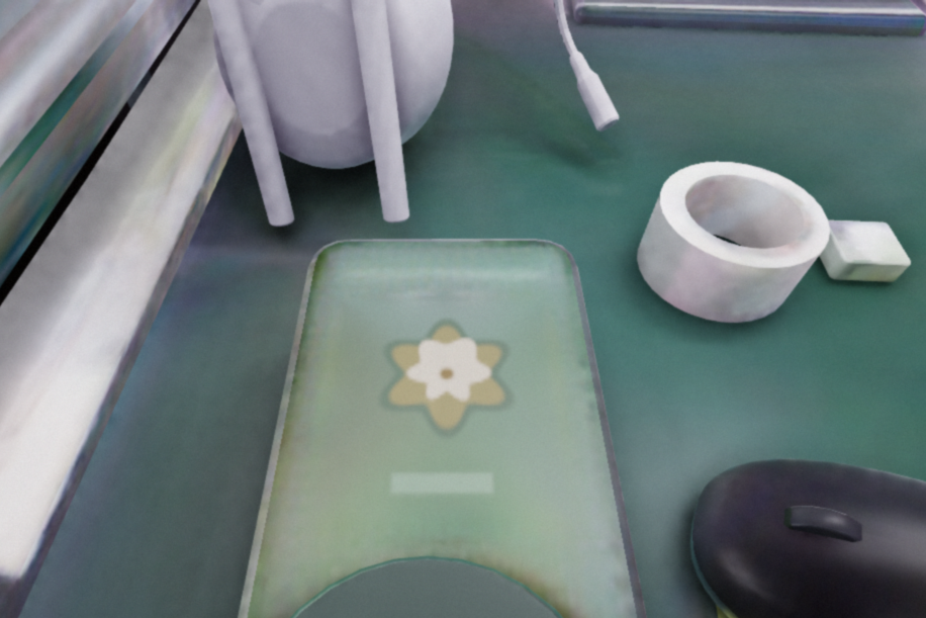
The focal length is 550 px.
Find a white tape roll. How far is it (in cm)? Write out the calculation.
Position in the image: (708, 273)
Edges: (653, 211), (805, 272)
Apparent size = √((805 − 653)² + (272 − 211)²) = 164 px
Real size ≈ 5.2 cm
Distance = focal length × real size ÷ apparent size = 550 × 5.2 ÷ 164 = 17.4 cm
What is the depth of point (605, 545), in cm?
10.6
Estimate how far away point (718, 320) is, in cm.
19.3
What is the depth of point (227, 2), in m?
0.170
